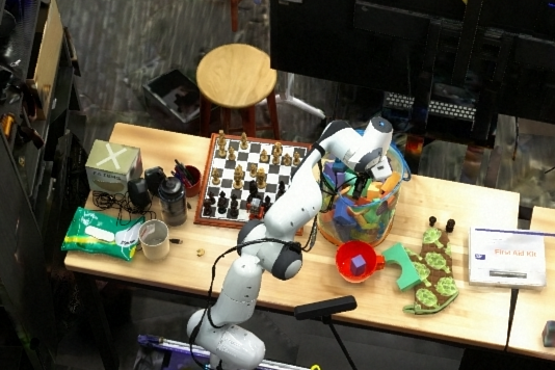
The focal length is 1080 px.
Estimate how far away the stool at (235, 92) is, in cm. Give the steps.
Real size ≈ 31.5 cm
Opposite edges: (199, 95), (274, 90)
Size in pixels = √((274 − 199)² + (95 − 90)²) = 75 px
Distance = focal length × real size ÷ size in pixels = 1080 × 31.5 ÷ 75 = 453.6 cm
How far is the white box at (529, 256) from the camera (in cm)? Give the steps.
Real size ≈ 20.5 cm
Opposite edges: (527, 289), (531, 230)
Size in pixels = √((531 − 527)² + (289 − 230)²) = 59 px
Distance = focal length × real size ÷ size in pixels = 1080 × 20.5 ÷ 59 = 375.3 cm
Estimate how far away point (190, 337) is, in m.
3.21
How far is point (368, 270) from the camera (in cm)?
365.6
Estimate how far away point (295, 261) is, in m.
3.10
